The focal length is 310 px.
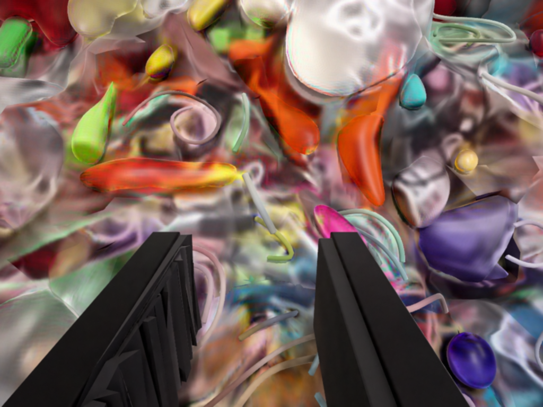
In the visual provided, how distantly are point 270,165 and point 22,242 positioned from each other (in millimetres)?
99

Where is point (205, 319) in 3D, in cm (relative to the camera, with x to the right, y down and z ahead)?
(-2.1, 3.7, 9.9)

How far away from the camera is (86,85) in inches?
5.98

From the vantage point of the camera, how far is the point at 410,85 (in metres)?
0.14

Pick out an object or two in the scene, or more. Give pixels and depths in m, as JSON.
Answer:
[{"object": "yellow oval toy", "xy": [156, 64], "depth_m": 0.150}, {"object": "lime green teardrop trinket", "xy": [94, 146], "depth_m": 0.127}, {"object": "grey oval toy", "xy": [430, 179], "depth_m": 0.148}, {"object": "purple toy", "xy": [470, 238], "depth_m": 0.140}]

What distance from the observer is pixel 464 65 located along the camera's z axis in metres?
0.15

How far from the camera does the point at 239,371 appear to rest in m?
0.10

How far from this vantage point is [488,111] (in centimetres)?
14.8

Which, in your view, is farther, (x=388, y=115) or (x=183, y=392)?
(x=388, y=115)

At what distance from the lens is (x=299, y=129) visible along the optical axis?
0.486 ft

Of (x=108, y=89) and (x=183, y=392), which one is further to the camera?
(x=108, y=89)

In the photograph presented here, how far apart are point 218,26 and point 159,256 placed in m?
0.14

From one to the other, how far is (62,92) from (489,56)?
0.21m

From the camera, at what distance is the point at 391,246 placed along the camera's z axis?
14.5 centimetres

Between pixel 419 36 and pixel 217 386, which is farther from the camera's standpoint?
pixel 419 36

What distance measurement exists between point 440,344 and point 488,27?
0.595 feet

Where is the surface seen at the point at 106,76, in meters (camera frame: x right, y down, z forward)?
(-0.082, -0.063, 0.155)

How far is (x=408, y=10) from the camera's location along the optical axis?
0.15m
